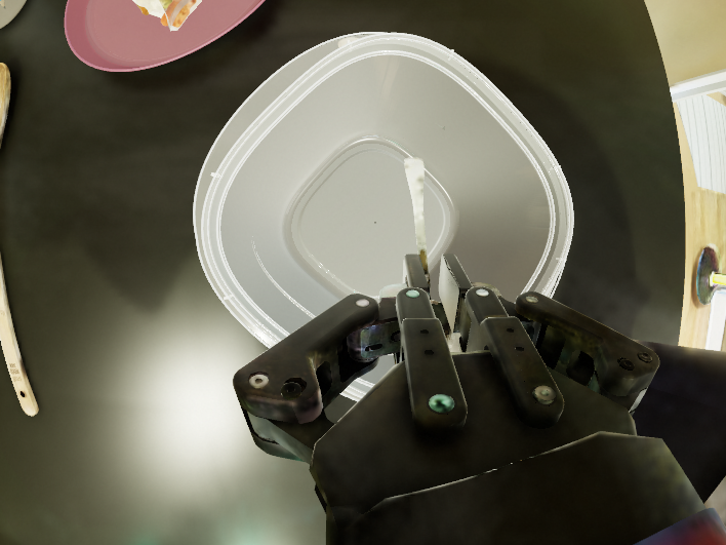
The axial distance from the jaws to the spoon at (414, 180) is 6 centimeters.
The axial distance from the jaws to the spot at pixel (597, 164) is 12 centimeters.
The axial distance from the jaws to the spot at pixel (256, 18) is 10 centimeters.
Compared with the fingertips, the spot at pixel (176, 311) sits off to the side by 16 centimeters left.
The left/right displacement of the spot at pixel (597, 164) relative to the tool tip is 17 centimeters right.
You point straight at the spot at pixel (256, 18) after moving 11 centimeters left and 15 centimeters up.
